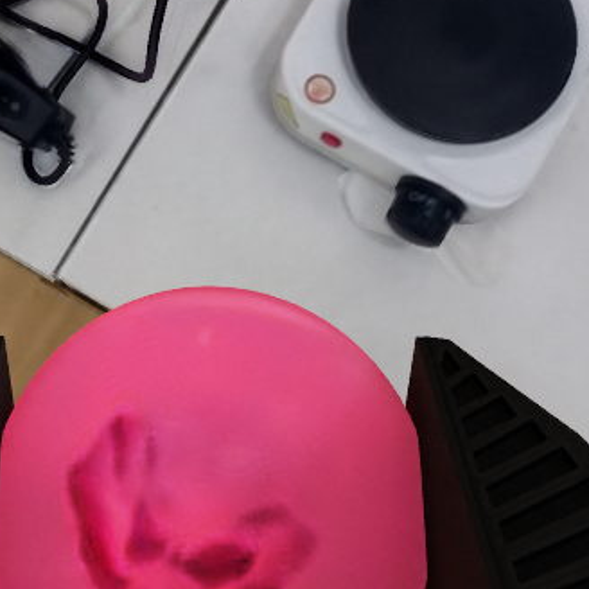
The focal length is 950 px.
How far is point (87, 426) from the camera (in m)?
0.12
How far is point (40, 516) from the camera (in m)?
0.12
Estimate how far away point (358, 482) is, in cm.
12.4
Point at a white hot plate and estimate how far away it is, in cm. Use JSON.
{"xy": [431, 130], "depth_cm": 42.6}
